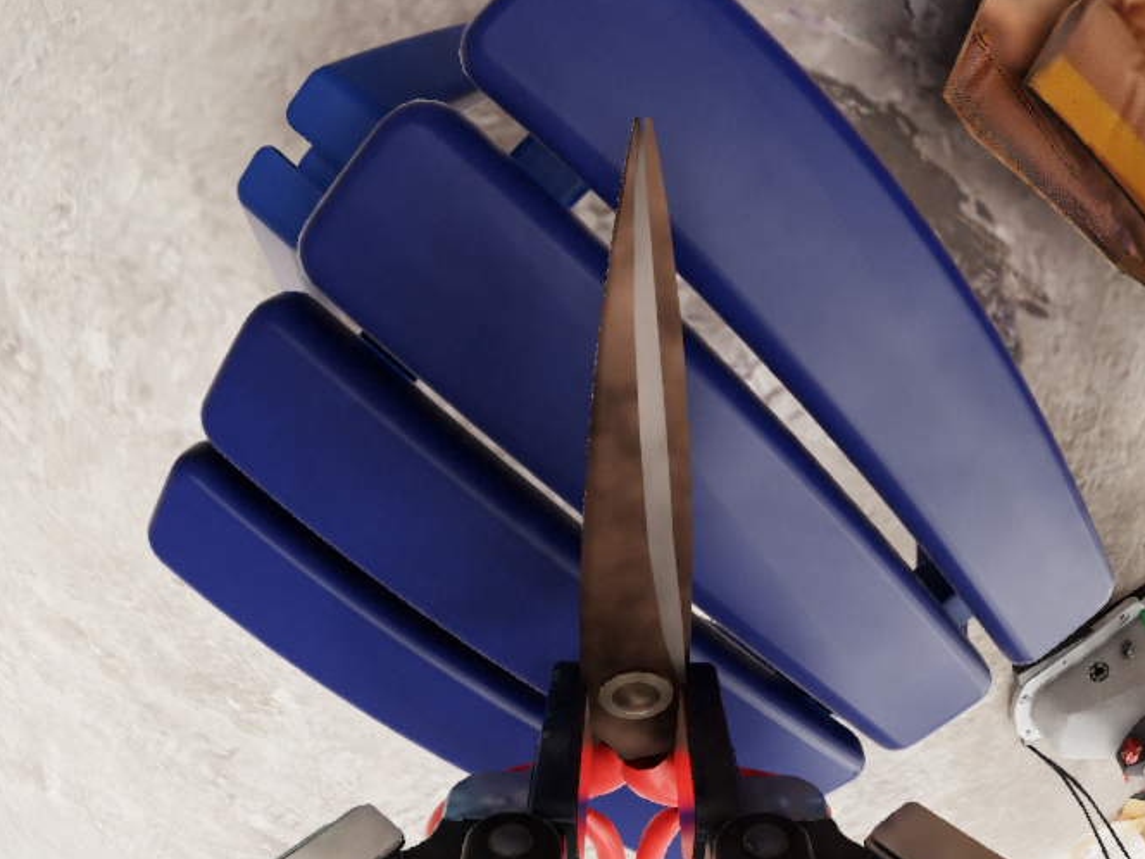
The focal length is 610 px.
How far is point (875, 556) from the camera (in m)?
0.139
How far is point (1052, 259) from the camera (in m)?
0.334
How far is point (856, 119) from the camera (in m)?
0.304
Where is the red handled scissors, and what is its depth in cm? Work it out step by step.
Pixel: (621, 678)
Opposite edges: (583, 514), (691, 511)
Span in the image = √((691 - 583)² + (514 - 511)²) = 108 px
Actual span ≈ 1.5 cm
Depth = focal length · actual span / span in the image = 610 · 1.5 / 108 = 8.5 cm
